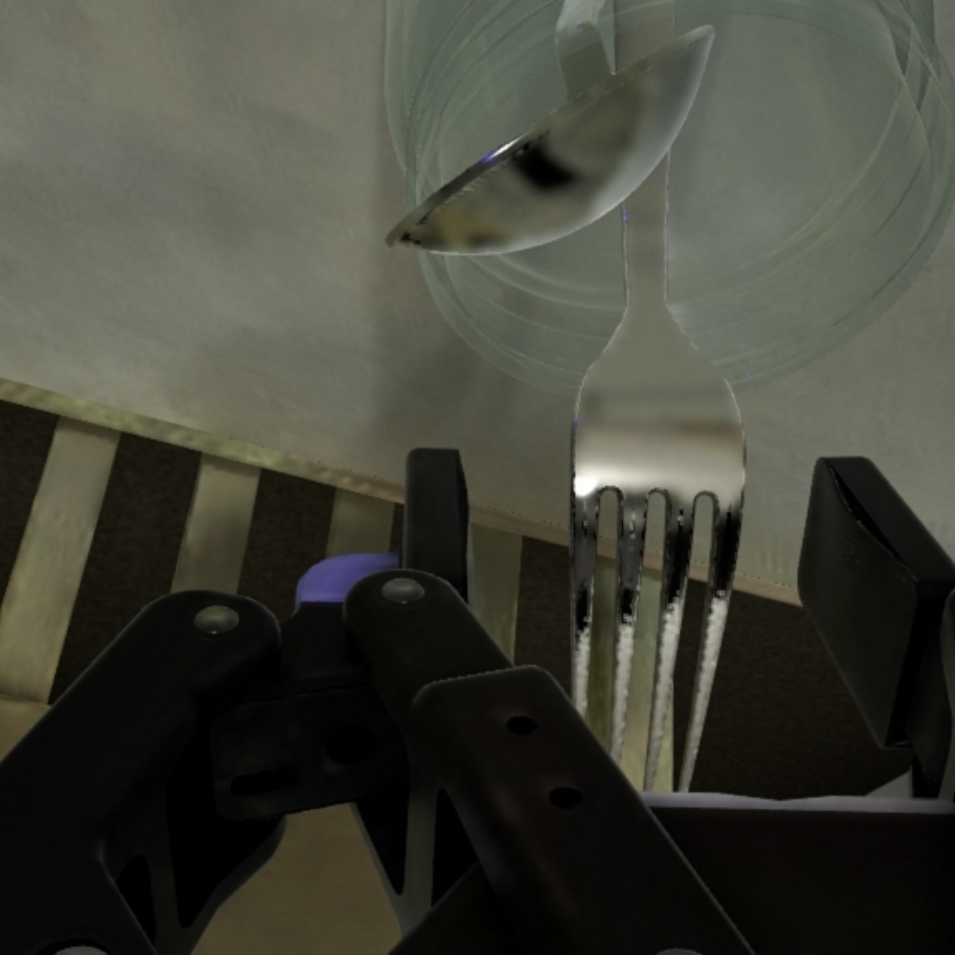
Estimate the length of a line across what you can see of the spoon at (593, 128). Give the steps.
Real size ~ 3.0 cm
Edge pixels: (468, 255), (687, 33)
Size in the image = sqrt((687 - 468)**2 + (255 - 33)**2) = 312 px
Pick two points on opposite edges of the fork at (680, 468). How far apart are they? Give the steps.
Real size ~ 2.5 cm
Edge pixels: (570, 467), (745, 470)
Size in the image = sqrt((745 - 570)**2 + (470 - 467)**2) = 175 px
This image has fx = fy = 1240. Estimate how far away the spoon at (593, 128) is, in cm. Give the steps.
Depth = focal length * real size / size in the image = 1240 * 3.0 / 312 = 11.9 cm
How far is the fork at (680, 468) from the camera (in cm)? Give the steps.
Depth = focal length * real size / size in the image = 1240 * 2.5 / 175 = 17.7 cm
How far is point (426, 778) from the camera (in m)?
0.10
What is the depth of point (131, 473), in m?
1.63
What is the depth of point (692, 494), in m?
0.17
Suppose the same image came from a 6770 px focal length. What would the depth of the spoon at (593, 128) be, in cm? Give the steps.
Depth = focal length * real size / size in the image = 6770 * 3.0 / 312 = 65.1 cm
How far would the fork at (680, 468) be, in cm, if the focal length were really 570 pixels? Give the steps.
Depth = focal length * real size / size in the image = 570 * 2.5 / 175 = 8.1 cm
